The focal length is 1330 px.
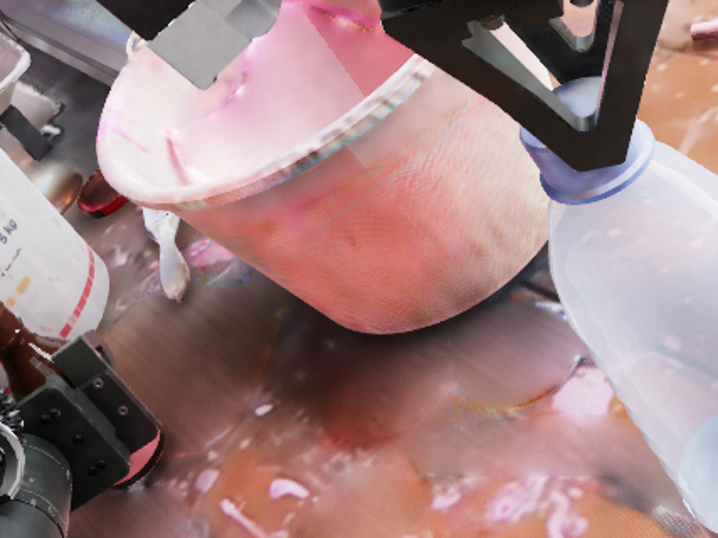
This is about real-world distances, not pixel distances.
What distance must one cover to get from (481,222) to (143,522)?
0.248 metres

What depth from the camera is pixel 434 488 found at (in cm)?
62.8

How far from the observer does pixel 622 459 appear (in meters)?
0.584

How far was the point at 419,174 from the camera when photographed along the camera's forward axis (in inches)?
24.16

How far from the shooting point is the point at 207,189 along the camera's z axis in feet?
1.955

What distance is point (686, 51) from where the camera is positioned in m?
0.741

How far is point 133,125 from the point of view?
717mm

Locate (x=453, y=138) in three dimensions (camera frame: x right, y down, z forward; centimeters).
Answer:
(4.2, -5.9, 61.3)

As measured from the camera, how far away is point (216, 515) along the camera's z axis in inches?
27.33

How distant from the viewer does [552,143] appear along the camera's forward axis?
0.357 metres

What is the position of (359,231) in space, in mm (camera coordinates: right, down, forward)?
(-1, -18, 629)
